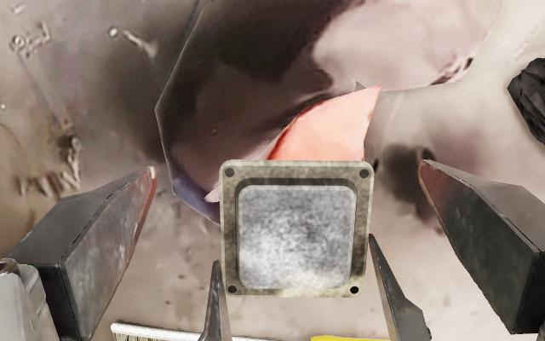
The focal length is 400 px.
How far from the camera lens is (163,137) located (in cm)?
30.3

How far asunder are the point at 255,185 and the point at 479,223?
0.296 feet

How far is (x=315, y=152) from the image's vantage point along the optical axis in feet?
0.959

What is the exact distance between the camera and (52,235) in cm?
8.2

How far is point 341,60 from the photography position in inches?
10.43

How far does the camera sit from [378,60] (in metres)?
0.253

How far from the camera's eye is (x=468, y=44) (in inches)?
9.86

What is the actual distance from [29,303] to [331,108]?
24.4 centimetres

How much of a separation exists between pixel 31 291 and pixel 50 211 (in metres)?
0.029

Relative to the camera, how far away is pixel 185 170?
29.6 centimetres

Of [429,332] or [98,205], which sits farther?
[429,332]

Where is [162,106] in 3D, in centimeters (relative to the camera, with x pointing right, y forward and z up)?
(-8.1, 29.7, 4.7)

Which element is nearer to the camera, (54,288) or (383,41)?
(54,288)

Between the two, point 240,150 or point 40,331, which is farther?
point 240,150

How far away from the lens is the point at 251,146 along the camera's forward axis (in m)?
0.298

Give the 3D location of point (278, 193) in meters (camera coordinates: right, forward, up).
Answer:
(0.002, 0.165, -0.009)

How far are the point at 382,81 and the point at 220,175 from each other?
0.158 metres
